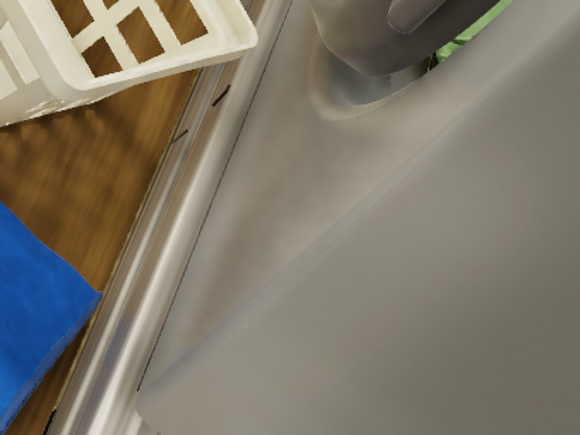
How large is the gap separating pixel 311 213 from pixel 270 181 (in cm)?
6.9

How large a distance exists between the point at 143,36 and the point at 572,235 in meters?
0.30

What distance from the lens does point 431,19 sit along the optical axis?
3.914 feet

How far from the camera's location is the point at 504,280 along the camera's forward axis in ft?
3.81

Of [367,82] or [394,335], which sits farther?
[367,82]

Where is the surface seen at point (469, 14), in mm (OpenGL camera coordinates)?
(56, 63, -1186)

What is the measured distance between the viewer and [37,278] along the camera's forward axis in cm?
128.2

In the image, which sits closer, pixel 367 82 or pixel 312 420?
pixel 312 420

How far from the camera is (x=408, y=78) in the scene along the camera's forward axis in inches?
51.77

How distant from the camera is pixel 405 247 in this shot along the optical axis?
1.16 meters

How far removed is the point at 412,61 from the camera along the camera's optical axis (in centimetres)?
121.7

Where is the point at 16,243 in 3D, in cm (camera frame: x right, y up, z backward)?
(-9.2, -0.9, -128.4)

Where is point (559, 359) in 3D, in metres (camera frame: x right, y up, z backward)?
(0.083, -0.044, -1.177)

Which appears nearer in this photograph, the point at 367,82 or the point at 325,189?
the point at 325,189

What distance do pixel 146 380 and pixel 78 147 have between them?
13.3 cm

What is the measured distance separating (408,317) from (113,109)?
22.6 centimetres

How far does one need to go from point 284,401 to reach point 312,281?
55 millimetres

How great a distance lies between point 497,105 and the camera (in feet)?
3.67

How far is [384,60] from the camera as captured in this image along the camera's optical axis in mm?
1227

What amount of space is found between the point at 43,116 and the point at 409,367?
0.701ft

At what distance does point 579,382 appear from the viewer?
118.1 centimetres
